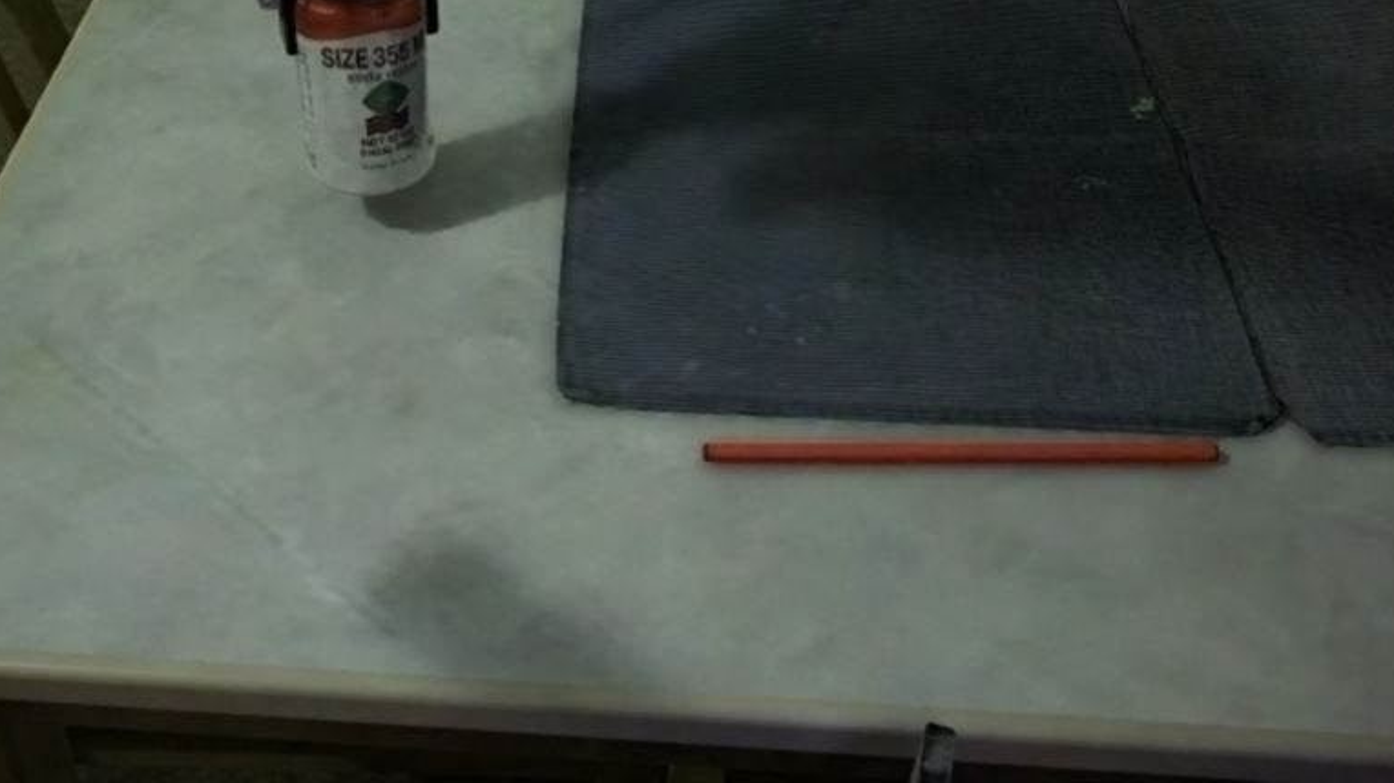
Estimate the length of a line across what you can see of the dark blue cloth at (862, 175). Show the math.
Physical span ≈ 33.5 cm
Edge pixels: (569, 162), (1192, 190)
Span in the image = sqrt((1192 - 569)^2 + (190 - 162)^2) = 624 px
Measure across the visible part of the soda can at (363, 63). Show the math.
Physical span ≈ 6.2 cm
Edge pixels: (297, 68), (426, 59)
Span in the image = sqrt((426 - 297)^2 + (68 - 59)^2) = 129 px
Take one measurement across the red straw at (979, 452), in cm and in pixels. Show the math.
Physical span ≈ 22.9 cm
Edge pixels: (702, 452), (1218, 452)
Span in the image = 1218 - 702 = 516 px
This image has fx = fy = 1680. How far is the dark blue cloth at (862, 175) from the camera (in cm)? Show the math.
Depth = focal length * physical span / span in the image = 1680 * 33.5 / 624 = 90.2 cm
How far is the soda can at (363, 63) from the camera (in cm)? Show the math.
Depth = focal length * physical span / span in the image = 1680 * 6.2 / 129 = 80.7 cm
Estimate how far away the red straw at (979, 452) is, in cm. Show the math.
Depth = focal length * physical span / span in the image = 1680 * 22.9 / 516 = 74.6 cm
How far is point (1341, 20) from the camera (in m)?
1.03
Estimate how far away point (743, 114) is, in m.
0.95
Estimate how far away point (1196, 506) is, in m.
0.73
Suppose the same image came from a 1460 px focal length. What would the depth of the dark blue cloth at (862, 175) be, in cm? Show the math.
Depth = focal length * physical span / span in the image = 1460 * 33.5 / 624 = 78.4 cm
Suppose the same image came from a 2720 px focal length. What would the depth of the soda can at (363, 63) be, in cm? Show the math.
Depth = focal length * physical span / span in the image = 2720 * 6.2 / 129 = 130.7 cm
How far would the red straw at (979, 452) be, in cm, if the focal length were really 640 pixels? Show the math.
Depth = focal length * physical span / span in the image = 640 * 22.9 / 516 = 28.4 cm
